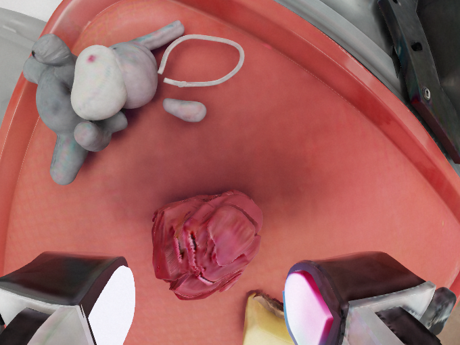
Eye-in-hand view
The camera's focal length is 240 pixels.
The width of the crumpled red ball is 1.8 inches.
